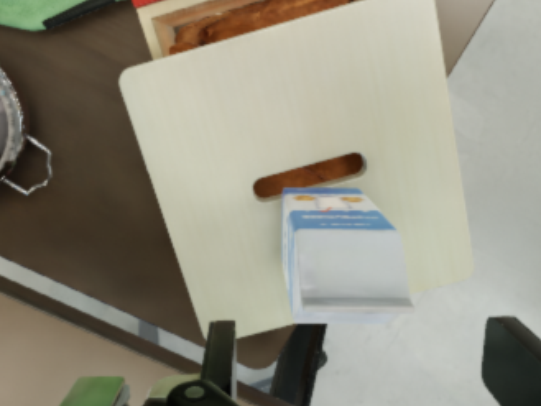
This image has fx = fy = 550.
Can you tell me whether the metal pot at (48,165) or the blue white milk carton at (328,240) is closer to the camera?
the blue white milk carton
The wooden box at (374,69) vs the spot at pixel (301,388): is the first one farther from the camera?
No.
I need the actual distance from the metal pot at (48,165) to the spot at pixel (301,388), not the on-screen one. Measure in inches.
I get 8.7 in.
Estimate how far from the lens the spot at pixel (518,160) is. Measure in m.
Depth: 1.127 m.
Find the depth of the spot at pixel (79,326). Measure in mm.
275 mm or so.
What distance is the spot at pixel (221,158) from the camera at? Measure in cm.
Roughly 27.3 cm.
